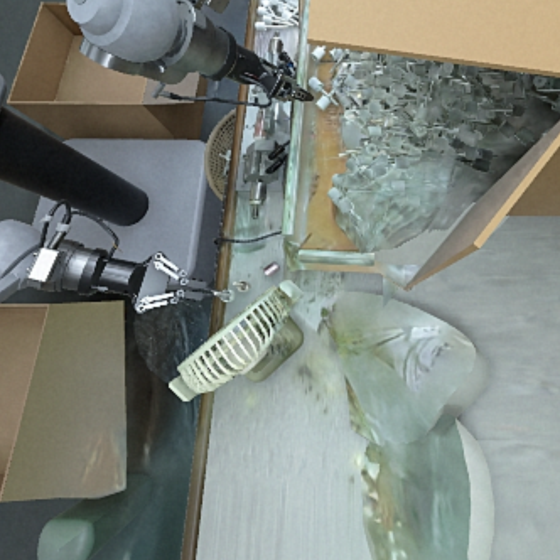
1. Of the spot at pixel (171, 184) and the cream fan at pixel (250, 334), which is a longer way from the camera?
spot at pixel (171, 184)
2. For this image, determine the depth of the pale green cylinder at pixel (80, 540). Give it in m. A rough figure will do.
1.19
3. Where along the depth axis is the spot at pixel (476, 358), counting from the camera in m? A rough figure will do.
0.63
